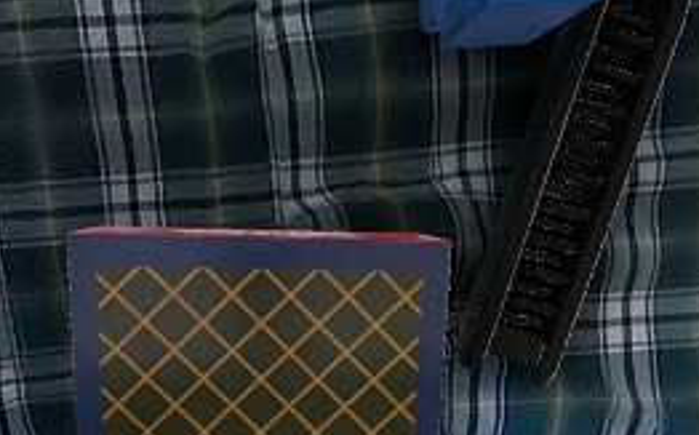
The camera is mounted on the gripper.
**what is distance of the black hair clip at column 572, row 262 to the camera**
Looks like 13.9 cm.

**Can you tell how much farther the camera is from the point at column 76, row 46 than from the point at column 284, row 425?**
4.2 cm.

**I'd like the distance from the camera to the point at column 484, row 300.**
That's 13.5 cm.

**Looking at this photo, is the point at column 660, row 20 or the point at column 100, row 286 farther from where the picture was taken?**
The point at column 660, row 20, by depth.

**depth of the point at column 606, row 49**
Somewhere near 13.8 cm.

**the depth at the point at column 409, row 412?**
About 9.5 cm from the camera.

